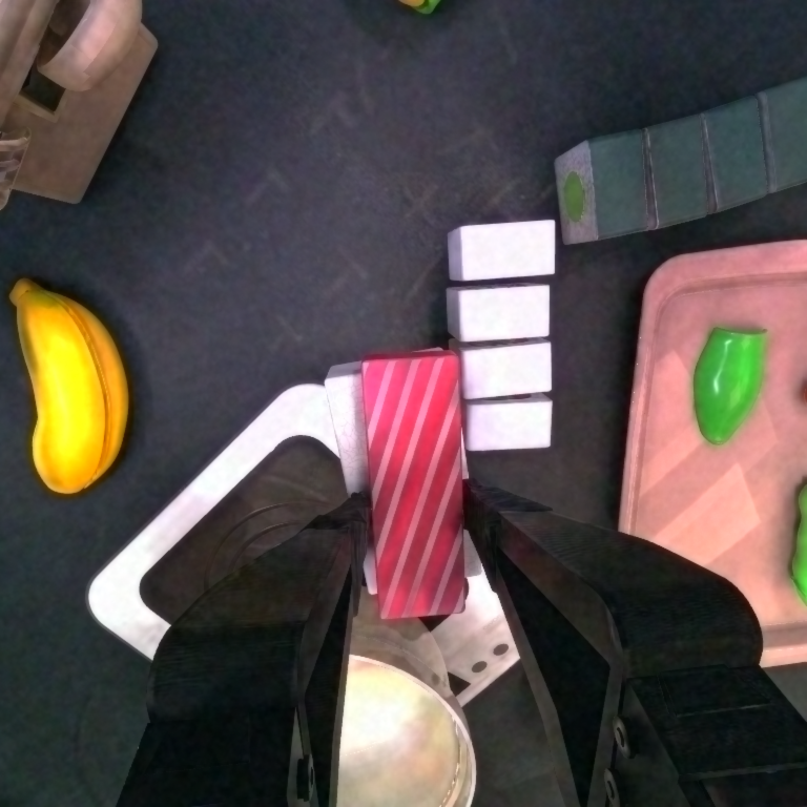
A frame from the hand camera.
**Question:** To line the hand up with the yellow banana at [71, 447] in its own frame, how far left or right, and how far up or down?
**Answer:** left 137 millimeters, then down 21 millimeters

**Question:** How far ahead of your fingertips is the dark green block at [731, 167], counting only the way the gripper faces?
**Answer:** 84 millimeters

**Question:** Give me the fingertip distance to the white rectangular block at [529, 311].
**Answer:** 96 millimeters

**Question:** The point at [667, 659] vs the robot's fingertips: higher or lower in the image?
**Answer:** lower

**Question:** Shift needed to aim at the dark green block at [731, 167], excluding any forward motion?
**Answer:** right 126 millimeters, then up 84 millimeters

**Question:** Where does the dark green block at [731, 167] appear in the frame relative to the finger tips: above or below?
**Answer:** above

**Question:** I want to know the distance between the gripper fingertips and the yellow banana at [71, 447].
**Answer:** 155 millimeters

